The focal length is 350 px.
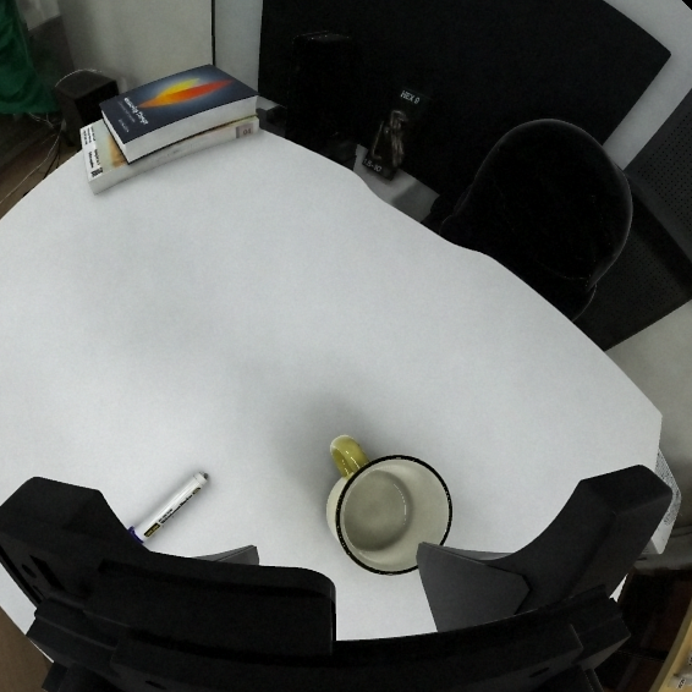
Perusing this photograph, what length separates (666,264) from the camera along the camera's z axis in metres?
0.495

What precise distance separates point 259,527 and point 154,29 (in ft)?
5.417

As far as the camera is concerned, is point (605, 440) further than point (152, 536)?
Yes

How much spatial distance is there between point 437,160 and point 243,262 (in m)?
0.577

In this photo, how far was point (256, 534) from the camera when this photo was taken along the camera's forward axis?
0.948 ft

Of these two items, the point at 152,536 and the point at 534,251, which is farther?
the point at 534,251

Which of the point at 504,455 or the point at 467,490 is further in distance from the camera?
the point at 504,455

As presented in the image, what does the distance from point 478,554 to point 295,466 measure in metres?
0.257

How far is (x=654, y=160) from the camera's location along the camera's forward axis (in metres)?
0.389

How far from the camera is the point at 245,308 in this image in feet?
1.243

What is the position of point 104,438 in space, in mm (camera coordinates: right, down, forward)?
(-252, 96, 290)

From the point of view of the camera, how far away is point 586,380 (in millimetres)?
442

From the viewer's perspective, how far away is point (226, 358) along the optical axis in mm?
352

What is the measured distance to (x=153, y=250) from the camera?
386 mm

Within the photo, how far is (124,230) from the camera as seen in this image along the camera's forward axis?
1.279 ft

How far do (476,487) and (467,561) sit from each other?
0.300 metres

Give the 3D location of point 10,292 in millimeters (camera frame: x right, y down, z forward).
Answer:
(-472, -81, 319)
